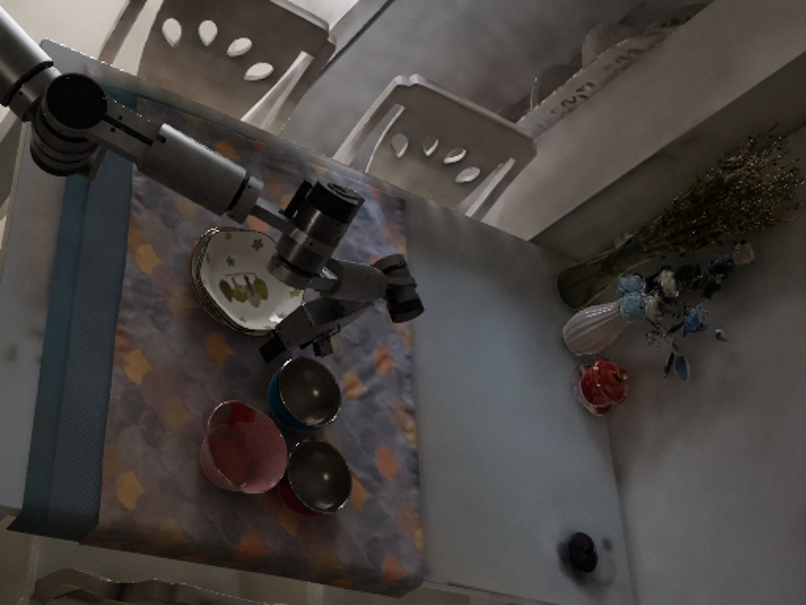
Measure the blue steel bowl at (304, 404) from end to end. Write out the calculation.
True size ≈ 12.7 cm
Endpoints: (278, 370), (330, 422)
Size in pixels = √((330 − 278)² + (422 − 370)²) = 74 px
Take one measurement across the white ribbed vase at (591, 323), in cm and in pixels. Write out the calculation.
True size ≈ 9.3 cm
Endpoints: (585, 308), (602, 349)
Size in pixels = √((602 − 585)² + (349 − 308)²) = 44 px
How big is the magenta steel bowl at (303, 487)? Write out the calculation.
True size ≈ 12.7 cm
Endpoints: (305, 516), (329, 444)
Size in pixels = √((329 − 305)² + (516 − 444)²) = 76 px
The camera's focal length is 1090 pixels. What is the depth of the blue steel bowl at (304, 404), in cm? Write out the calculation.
Depth = focal length × true size / size in pixels = 1090 × 12.7 / 74 = 187.1 cm
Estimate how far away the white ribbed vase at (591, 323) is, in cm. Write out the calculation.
Depth = focal length × true size / size in pixels = 1090 × 9.3 / 44 = 230.4 cm
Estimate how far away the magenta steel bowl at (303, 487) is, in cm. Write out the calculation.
Depth = focal length × true size / size in pixels = 1090 × 12.7 / 76 = 182.1 cm
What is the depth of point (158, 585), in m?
1.385
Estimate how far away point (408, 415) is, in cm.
198.8
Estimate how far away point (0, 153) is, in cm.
198.4
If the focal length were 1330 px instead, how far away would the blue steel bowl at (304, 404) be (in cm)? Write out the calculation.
Depth = focal length × true size / size in pixels = 1330 × 12.7 / 74 = 228.3 cm
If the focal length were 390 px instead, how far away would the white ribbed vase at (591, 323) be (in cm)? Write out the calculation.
Depth = focal length × true size / size in pixels = 390 × 9.3 / 44 = 82.4 cm
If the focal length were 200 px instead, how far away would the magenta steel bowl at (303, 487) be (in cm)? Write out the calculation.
Depth = focal length × true size / size in pixels = 200 × 12.7 / 76 = 33.4 cm
